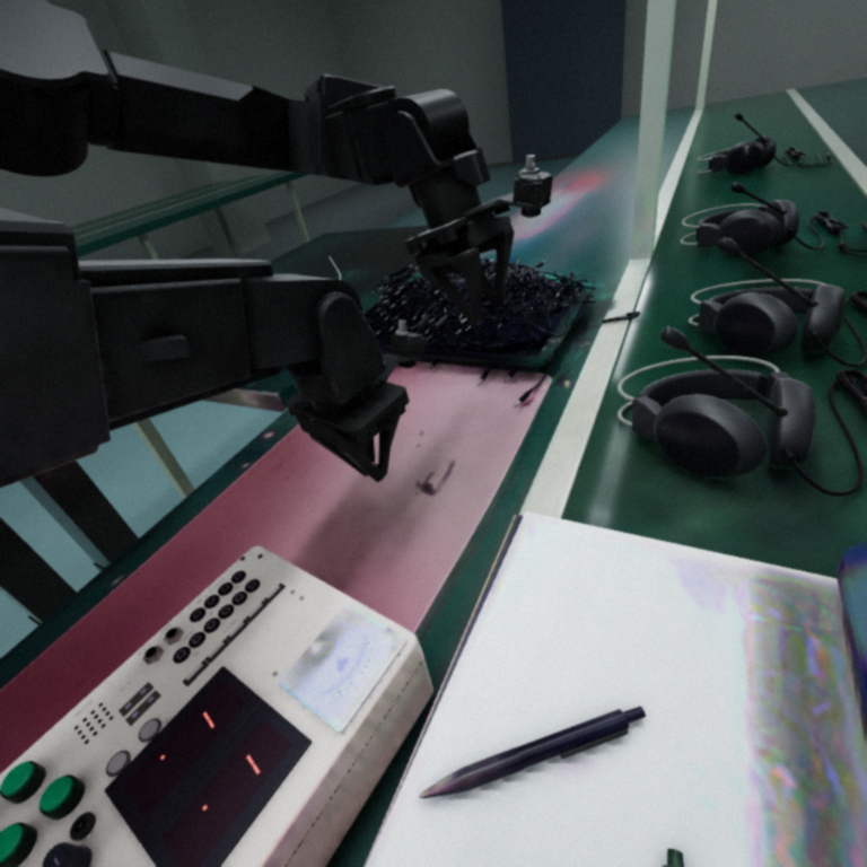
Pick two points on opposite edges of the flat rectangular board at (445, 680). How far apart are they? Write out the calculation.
Real size: about 22.5 cm
Opposite edges: (369, 852), (519, 514)
Size in pixels = sqrt((519 - 369)^2 + (852 - 514)^2) = 370 px
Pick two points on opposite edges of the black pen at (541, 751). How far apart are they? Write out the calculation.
Real size: about 12.3 cm
Opposite edges: (419, 797), (645, 713)
Size in pixels = sqrt((645 - 419)^2 + (797 - 713)^2) = 241 px
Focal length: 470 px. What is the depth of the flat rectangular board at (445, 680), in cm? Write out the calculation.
Distance from the camera = focal length * real size / size in pixels = 470 * 22.5 / 370 = 28.6 cm
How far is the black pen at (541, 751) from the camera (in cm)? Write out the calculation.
Distance from the camera = focal length * real size / size in pixels = 470 * 12.3 / 241 = 24.0 cm
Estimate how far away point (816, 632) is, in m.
0.269
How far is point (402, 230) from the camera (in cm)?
147.4
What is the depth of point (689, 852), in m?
0.206
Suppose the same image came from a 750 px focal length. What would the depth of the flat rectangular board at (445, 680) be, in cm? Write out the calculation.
Distance from the camera = focal length * real size / size in pixels = 750 * 22.5 / 370 = 45.6 cm
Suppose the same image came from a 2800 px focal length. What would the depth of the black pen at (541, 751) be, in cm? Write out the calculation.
Distance from the camera = focal length * real size / size in pixels = 2800 * 12.3 / 241 = 142.9 cm
